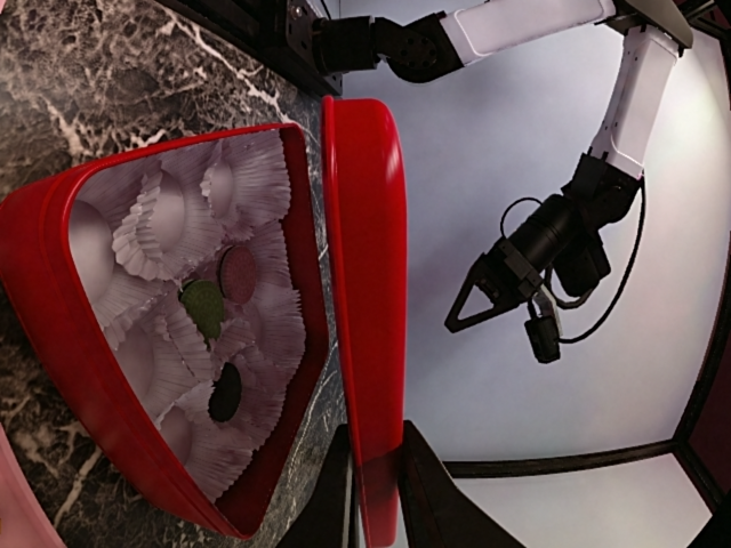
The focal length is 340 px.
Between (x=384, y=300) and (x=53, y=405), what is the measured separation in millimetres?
140

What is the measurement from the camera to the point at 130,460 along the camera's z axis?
0.341 feet

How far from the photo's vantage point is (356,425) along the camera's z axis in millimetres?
75

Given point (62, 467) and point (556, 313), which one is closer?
point (62, 467)

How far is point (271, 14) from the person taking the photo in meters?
0.23

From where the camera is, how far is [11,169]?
0.07 m

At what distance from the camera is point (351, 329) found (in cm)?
6.4

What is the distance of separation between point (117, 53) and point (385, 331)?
6.86 inches

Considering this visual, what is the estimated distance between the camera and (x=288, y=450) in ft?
0.63

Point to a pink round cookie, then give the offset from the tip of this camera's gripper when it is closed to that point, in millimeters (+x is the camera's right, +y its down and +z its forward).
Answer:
(234, 280), offset (-87, -46, 116)

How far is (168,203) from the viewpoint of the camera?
0.16 m

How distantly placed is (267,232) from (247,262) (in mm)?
28

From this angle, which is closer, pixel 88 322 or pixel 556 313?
pixel 88 322

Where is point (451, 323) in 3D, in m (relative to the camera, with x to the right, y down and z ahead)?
(0.094, 0.054, 0.362)

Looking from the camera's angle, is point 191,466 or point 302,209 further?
point 302,209

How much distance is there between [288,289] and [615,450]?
2.844ft

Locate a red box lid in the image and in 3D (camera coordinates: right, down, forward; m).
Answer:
[369, 306], at (0.001, 0.006, 0.062)

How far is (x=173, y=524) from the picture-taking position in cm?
14.5

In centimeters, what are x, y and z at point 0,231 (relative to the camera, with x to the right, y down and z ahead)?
(-11.7, -1.4, 6.4)
